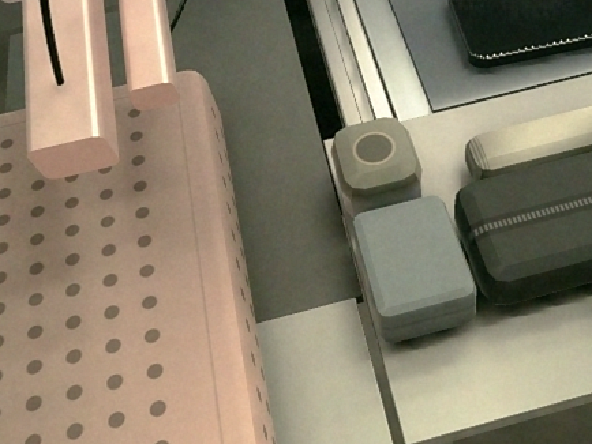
**Question:** Report the point-to-point distance between the dark grey case located at (534,229) and the black rounded slab located at (564,17).
**Answer:** 17.5 cm.

**Question:** More than 10 cm wide: is that true of the blue-grey box located at (413,256)? Reply YES or NO.
**Answer:** NO.

**Question:** How far does the dark grey case located at (534,229) lie from the point of view of this shot?
**Answer:** 33.7 cm.

**Question:** Range to the blue-grey box located at (413,256)?
**Answer:** 33.2 cm.

